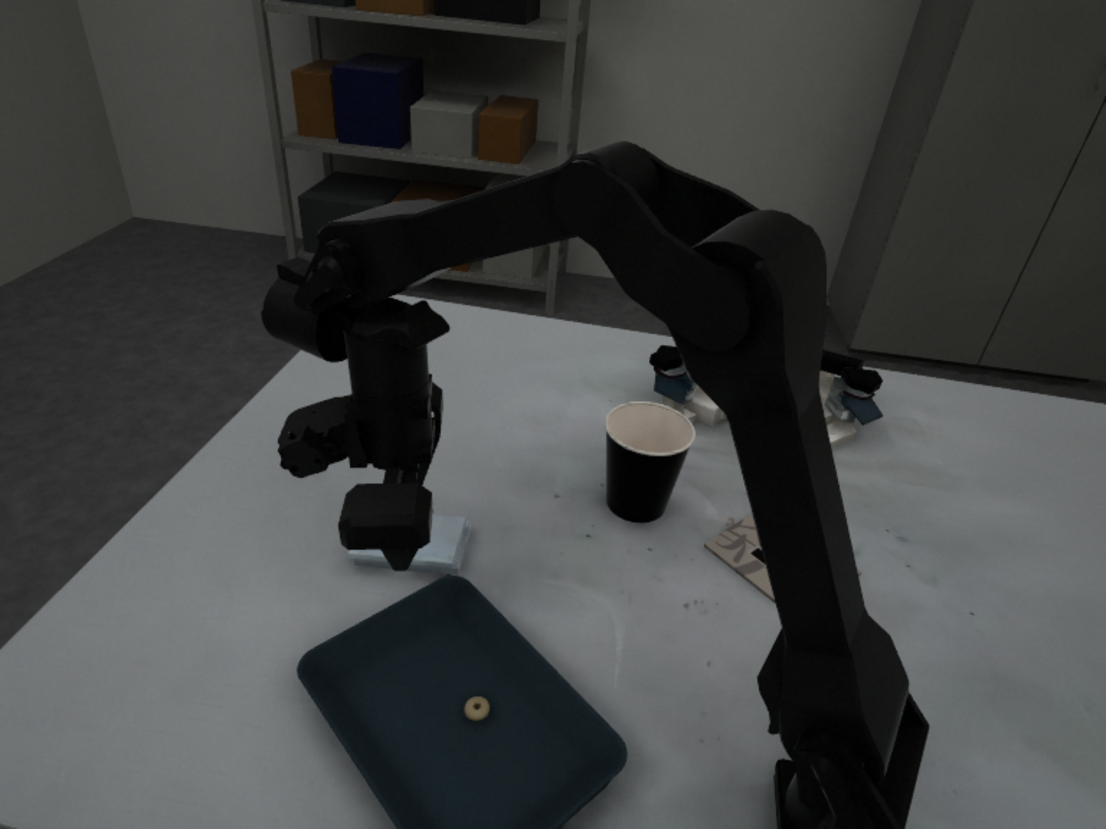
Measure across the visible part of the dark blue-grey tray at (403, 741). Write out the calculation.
Real size ≈ 14.9 cm
Edge pixels: (367, 782), (549, 664)
Size in pixels = sqrt((549 - 367)^2 + (782 - 664)^2) = 217 px
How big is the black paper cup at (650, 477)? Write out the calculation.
Real size ≈ 12.2 cm
Edge pixels: (650, 401), (650, 522)
Size in pixels = 522 - 401 = 121 px
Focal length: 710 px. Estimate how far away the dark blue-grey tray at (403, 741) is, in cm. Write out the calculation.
Distance = focal length * real size / size in pixels = 710 * 14.9 / 217 = 48.8 cm
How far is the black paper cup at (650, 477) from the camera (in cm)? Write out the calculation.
Distance = focal length * real size / size in pixels = 710 * 12.2 / 121 = 71.6 cm
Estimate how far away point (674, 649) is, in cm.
59.6
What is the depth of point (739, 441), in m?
0.357
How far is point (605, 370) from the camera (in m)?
0.964
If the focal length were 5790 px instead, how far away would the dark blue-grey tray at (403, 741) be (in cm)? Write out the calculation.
Distance = focal length * real size / size in pixels = 5790 * 14.9 / 217 = 397.6 cm
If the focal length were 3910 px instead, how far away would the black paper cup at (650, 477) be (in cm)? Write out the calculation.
Distance = focal length * real size / size in pixels = 3910 * 12.2 / 121 = 394.2 cm
